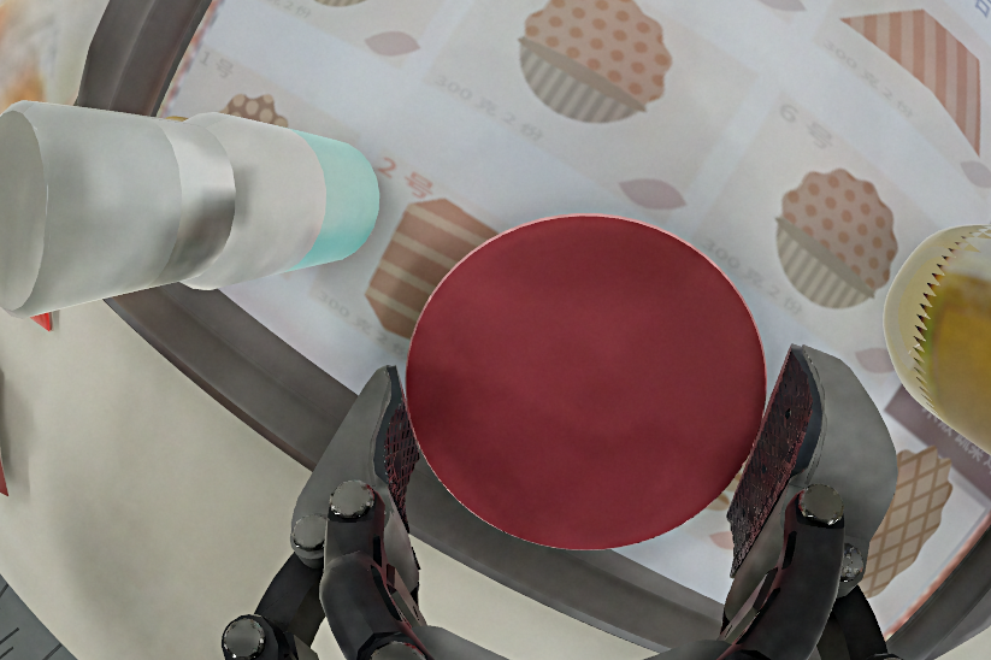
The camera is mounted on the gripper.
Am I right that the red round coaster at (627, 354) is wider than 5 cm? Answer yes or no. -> yes
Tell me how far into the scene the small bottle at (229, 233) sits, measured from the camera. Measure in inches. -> around 3.2 in
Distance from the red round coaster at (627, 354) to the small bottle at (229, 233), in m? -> around 0.090 m
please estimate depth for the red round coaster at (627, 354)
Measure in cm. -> around 12.2 cm
